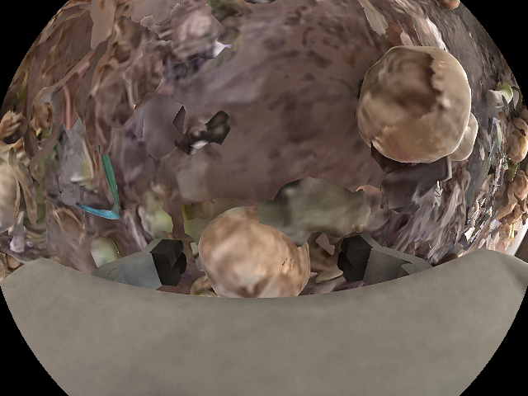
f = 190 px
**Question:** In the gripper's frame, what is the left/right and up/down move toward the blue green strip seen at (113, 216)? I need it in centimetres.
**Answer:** Left by 9.3 cm; up by 1.4 cm

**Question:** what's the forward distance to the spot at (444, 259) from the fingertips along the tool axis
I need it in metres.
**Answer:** 0.020 m

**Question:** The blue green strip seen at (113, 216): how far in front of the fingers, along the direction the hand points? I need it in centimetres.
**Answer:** 0.8 cm

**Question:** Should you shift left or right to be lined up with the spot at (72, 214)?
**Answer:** Left

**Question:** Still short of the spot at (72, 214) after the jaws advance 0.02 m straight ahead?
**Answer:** No

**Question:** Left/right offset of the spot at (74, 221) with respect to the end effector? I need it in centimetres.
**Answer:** Left by 14.6 cm

